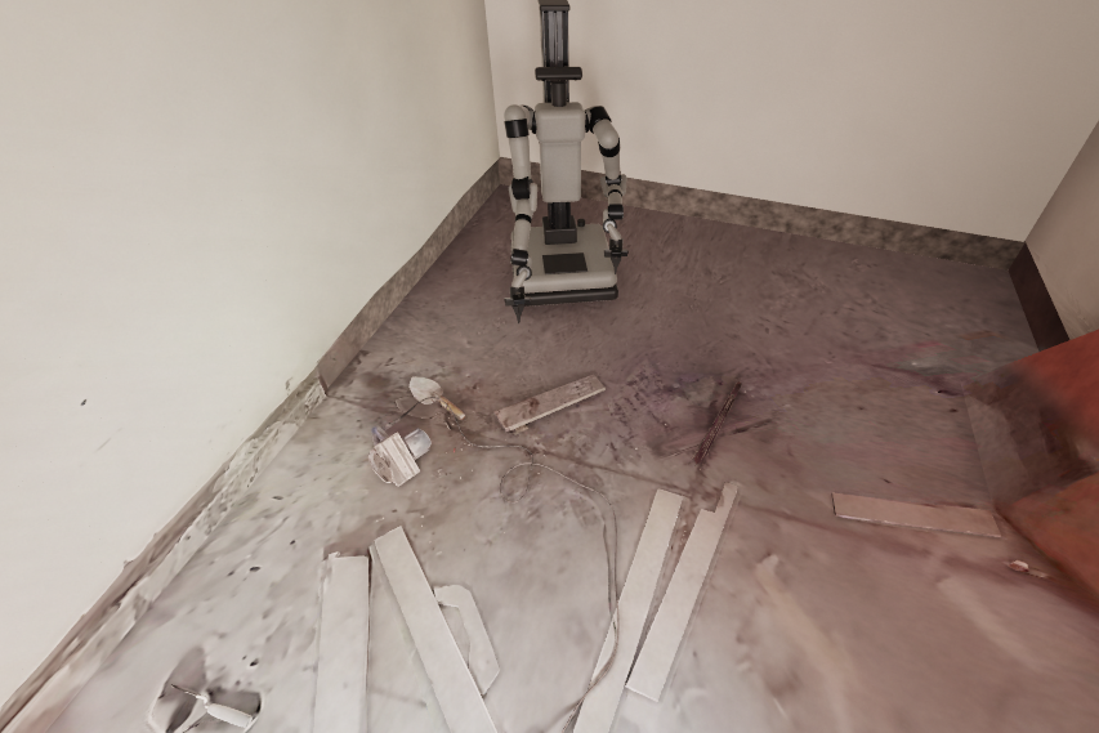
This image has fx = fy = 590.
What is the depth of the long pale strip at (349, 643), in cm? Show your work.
Actual span ≈ 14.2 cm
Endpoints: (319, 642), (369, 644)
Span in the image = √((369 - 319)² + (644 - 642)²) = 50 px
Distance from the camera = focal length · actual span / span in the image = 590 · 14.2 / 50 = 167.6 cm
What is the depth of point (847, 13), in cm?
262.6
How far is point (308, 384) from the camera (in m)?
2.279
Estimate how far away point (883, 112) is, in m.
2.859
